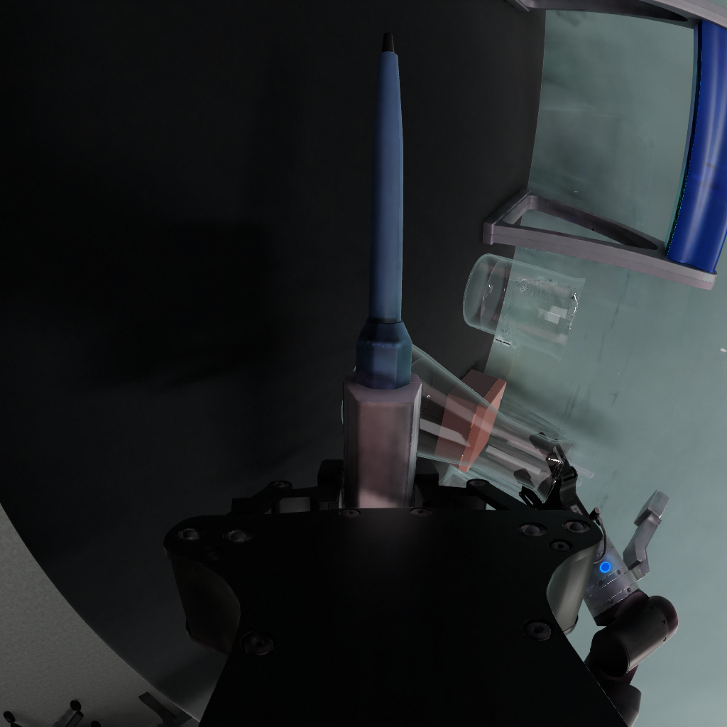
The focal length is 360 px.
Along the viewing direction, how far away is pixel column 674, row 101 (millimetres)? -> Approx. 274 millimetres.
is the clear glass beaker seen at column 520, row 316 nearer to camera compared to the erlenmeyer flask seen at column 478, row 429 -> No.
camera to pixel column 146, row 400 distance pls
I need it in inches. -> Approx. 5.0 inches.
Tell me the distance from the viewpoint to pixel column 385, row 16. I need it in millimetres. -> Approx. 137 millimetres.
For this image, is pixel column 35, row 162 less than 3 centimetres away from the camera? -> No.
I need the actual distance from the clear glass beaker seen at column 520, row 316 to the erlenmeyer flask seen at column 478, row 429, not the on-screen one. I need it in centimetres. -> Approx. 17.1 centimetres.
